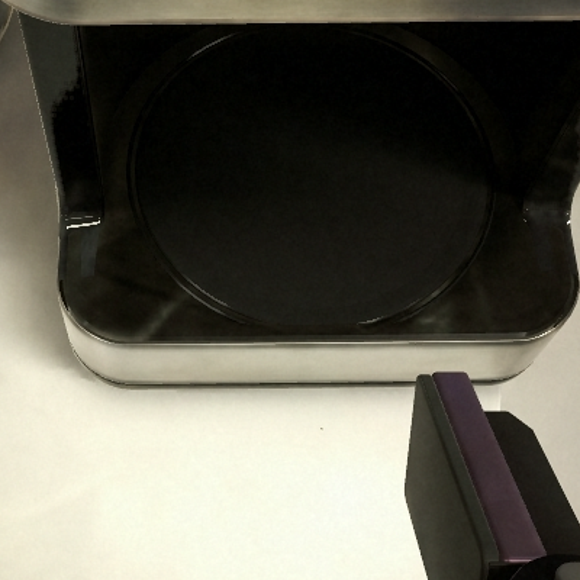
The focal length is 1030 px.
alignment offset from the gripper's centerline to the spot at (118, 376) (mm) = left 18 and down 124
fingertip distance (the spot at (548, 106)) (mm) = 285
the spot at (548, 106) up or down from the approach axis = down
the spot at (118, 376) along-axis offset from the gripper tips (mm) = 227
